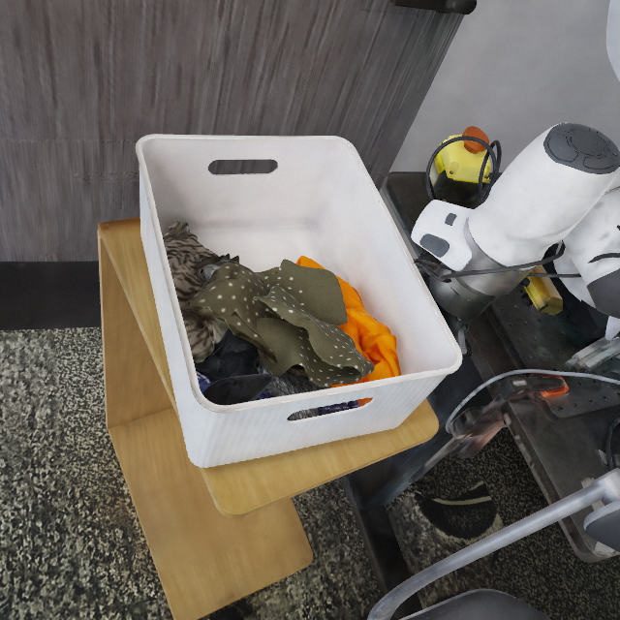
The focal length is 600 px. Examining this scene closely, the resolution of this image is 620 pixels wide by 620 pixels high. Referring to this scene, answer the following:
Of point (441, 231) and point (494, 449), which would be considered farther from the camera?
point (494, 449)

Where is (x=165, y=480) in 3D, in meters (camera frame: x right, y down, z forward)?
(-0.316, 0.373, 1.296)

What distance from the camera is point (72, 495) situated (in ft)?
4.094

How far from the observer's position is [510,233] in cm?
58.3

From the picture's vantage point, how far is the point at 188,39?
90.6cm

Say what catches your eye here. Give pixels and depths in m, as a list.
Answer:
- polka dot clothing [324, 354]: 0.651 m
- white basket [258, 212]: 0.885 m
- grey chair [597, 524]: 0.436 m
- clamp [477, 419]: 0.758 m

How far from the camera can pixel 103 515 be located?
124.1 centimetres

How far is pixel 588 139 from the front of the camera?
21.30 inches

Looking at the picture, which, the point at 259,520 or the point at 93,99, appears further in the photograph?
the point at 259,520

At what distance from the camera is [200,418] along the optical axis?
0.560 meters

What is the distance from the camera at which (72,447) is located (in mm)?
1304

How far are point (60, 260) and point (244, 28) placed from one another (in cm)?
63.3

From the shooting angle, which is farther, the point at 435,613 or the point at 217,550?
the point at 217,550

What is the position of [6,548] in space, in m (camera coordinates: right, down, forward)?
(-0.593, 0.466, 1.161)

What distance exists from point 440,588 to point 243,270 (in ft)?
3.269

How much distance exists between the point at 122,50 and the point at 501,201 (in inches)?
25.08

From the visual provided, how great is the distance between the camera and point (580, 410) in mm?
744

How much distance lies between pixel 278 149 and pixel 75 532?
895 millimetres
